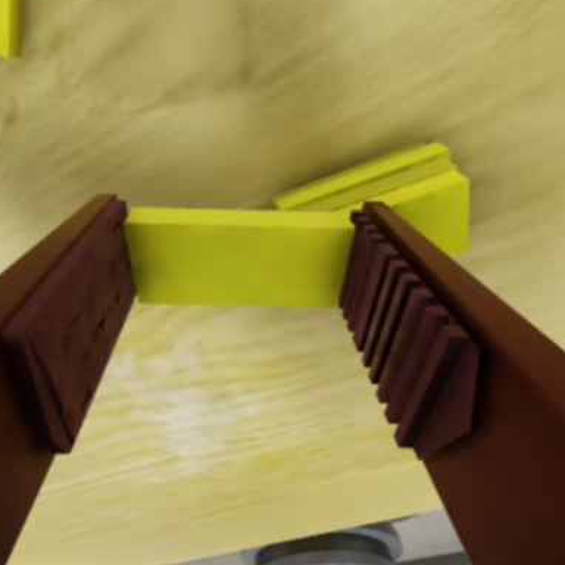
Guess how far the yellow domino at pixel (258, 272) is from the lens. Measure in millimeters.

76 mm

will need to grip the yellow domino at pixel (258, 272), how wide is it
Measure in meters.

0.021 m

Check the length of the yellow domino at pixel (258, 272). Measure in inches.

1.8 in

